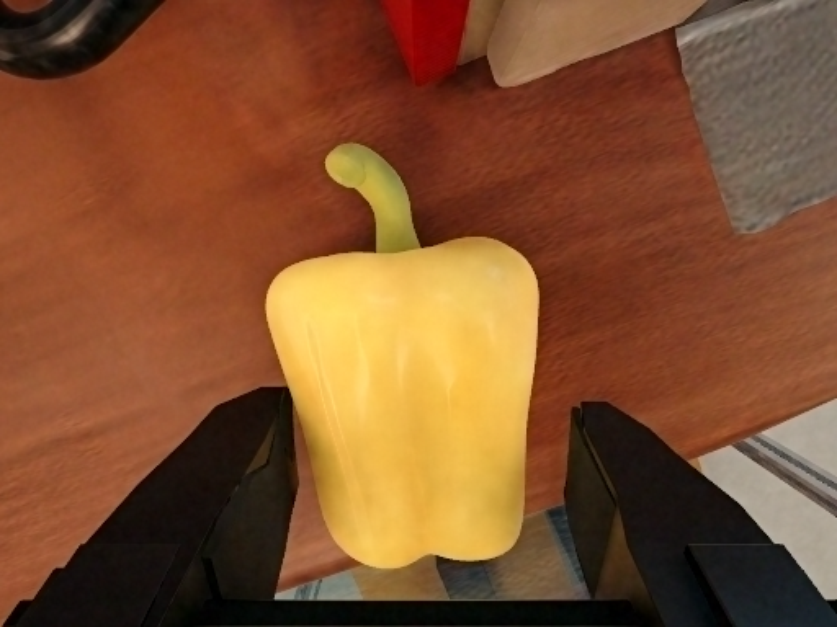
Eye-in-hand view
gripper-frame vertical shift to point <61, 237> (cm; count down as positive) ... -2.7
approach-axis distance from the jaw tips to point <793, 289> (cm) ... 2.8
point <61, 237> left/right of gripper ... left
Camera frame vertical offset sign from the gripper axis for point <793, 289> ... up
